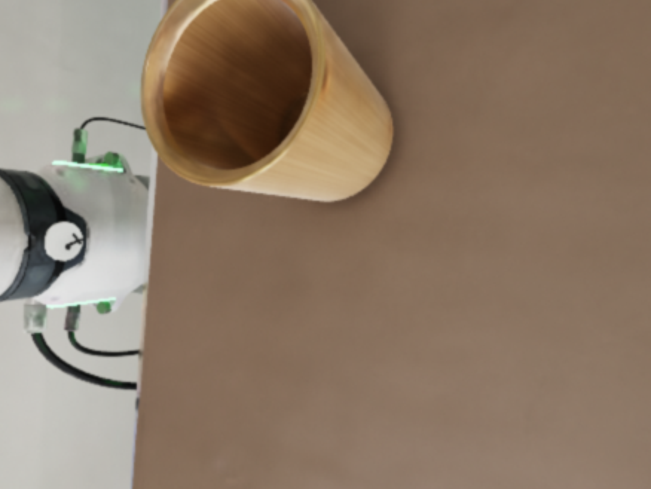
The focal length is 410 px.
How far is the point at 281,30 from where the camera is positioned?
18.4 cm

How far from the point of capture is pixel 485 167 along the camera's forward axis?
24.4 centimetres

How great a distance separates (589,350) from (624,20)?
17.4cm

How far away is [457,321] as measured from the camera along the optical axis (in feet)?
0.832

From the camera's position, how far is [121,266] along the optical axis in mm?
418

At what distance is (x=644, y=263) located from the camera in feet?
0.725

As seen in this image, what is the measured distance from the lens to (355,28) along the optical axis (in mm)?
266

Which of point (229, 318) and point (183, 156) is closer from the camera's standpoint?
point (183, 156)

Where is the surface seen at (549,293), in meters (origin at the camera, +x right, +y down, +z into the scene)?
(0.124, 0.027, 0.236)

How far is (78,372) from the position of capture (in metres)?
0.513

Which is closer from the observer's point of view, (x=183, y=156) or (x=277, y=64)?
(x=183, y=156)

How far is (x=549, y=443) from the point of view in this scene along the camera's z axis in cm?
24.0

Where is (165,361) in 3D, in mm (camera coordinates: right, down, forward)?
(-132, 96, 333)

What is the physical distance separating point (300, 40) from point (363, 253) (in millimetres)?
134

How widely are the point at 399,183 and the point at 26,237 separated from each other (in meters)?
0.299

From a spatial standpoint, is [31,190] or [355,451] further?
[31,190]

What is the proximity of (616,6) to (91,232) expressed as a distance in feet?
1.380
